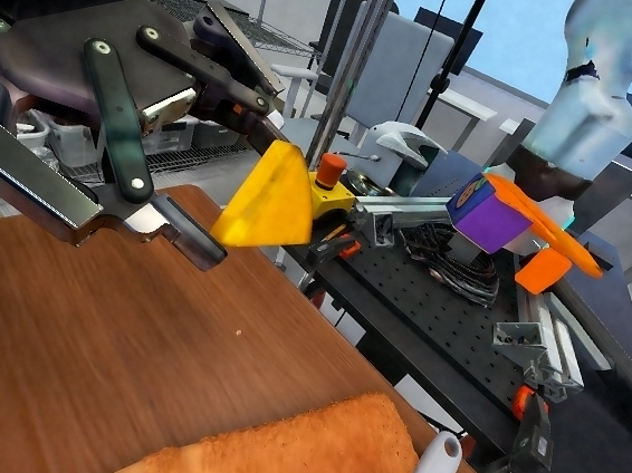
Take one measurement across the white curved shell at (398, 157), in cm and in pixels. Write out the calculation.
Real size ≈ 12.7 cm
Edge pixels: (368, 132), (422, 176)
Size in pixels = √((422 − 368)² + (176 − 132)²) = 70 px
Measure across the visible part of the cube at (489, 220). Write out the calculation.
Real size ≈ 9.4 cm
Edge pixels: (459, 192), (510, 240)
Size in pixels = √((510 − 459)² + (240 − 192)²) = 70 px
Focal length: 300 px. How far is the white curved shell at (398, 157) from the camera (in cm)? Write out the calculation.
Distance = focal length × real size / size in pixels = 300 × 12.7 / 70 = 54.4 cm
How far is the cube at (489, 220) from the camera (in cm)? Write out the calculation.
Distance = focal length × real size / size in pixels = 300 × 9.4 / 70 = 40.3 cm
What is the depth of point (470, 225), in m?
0.409
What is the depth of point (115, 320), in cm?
21.1
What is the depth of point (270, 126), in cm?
17.1
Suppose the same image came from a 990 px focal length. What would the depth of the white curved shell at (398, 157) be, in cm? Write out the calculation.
Distance = focal length × real size / size in pixels = 990 × 12.7 / 70 = 179.6 cm
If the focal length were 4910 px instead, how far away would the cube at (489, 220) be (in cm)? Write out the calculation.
Distance = focal length × real size / size in pixels = 4910 × 9.4 / 70 = 659.3 cm
